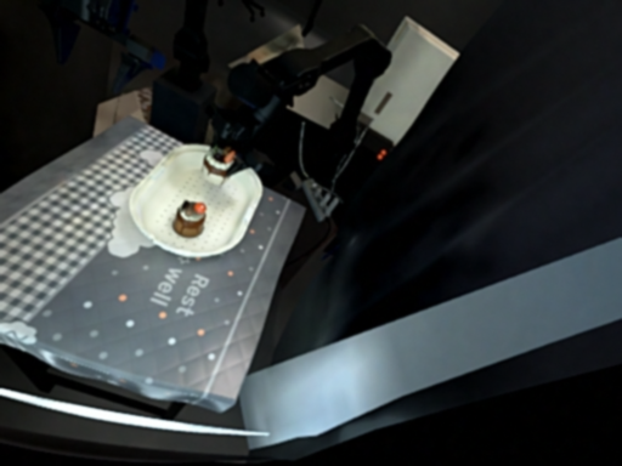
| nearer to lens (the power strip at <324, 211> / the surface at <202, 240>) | The surface at <202, 240> |
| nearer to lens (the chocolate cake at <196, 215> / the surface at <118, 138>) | The chocolate cake at <196, 215> |
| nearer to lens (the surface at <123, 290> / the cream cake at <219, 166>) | The surface at <123, 290> |
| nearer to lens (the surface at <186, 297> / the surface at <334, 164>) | The surface at <186, 297> |
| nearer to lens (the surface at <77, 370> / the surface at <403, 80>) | The surface at <77, 370> |
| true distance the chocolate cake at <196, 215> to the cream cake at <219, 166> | 115 mm |
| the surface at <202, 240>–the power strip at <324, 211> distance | 741 mm |
